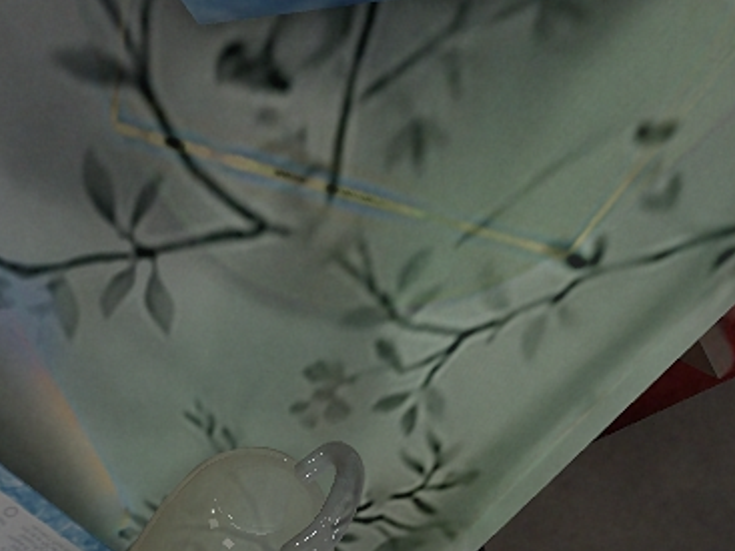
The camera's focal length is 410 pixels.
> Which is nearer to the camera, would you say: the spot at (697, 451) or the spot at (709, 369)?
the spot at (709, 369)
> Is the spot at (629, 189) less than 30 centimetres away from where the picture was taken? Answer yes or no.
yes
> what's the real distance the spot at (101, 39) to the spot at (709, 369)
about 58.8 centimetres
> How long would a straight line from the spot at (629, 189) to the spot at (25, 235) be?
about 28.1 centimetres
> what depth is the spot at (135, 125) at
about 18.6 centimetres
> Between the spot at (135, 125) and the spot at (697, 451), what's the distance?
about 138.7 centimetres
